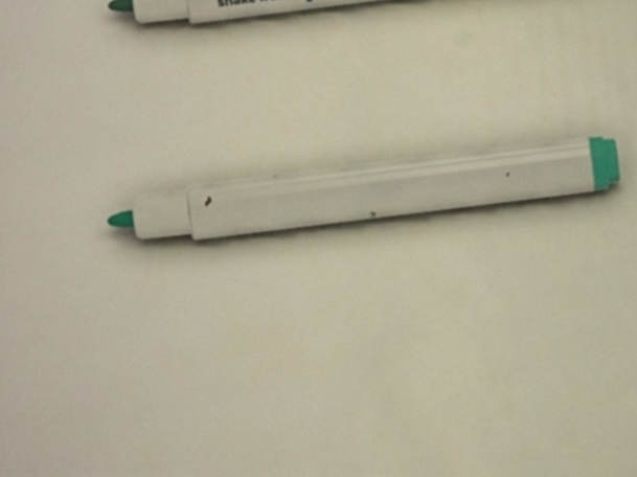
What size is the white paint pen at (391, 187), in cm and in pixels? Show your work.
Physical size ≈ 11.1 cm
Endpoints: (107, 222), (617, 160)
Size in the image = sqrt((617 - 107)^2 + (222 - 160)^2) = 514 px
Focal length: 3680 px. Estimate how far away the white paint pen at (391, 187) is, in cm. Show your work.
Depth = focal length * physical size / size in the image = 3680 * 11.1 / 514 = 79.5 cm
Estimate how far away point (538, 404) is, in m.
0.772
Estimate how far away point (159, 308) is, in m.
0.791
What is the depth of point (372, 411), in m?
0.773
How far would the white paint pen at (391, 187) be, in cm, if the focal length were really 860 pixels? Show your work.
Depth = focal length * physical size / size in the image = 860 * 11.1 / 514 = 18.6 cm
